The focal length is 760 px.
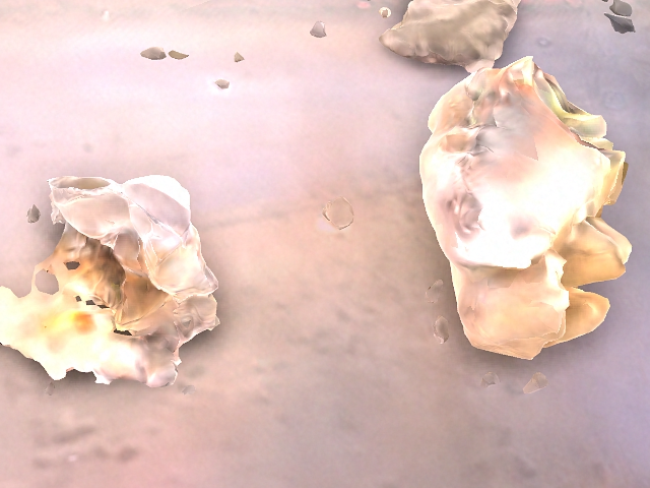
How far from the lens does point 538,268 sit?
18.8 centimetres

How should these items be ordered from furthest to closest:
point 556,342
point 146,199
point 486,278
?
1. point 556,342
2. point 486,278
3. point 146,199

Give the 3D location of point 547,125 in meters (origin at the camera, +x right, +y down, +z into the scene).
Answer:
(0.061, -0.032, 0.208)

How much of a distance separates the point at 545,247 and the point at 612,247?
0.78 inches

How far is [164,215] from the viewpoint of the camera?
175 millimetres

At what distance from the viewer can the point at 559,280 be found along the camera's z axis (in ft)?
0.622

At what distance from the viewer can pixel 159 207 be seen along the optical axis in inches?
6.84

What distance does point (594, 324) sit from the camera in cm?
21.2

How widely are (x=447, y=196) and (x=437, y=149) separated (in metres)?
0.020

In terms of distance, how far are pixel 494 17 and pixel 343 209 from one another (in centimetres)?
10.8

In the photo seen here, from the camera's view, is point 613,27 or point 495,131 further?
point 613,27

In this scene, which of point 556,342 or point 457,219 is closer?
point 457,219

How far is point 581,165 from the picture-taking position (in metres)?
0.201

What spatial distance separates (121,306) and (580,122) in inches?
5.57

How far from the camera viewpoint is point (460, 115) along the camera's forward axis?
21.9 centimetres

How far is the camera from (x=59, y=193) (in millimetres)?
183

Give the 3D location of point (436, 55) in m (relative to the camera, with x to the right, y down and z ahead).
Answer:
(0.040, -0.069, 0.277)
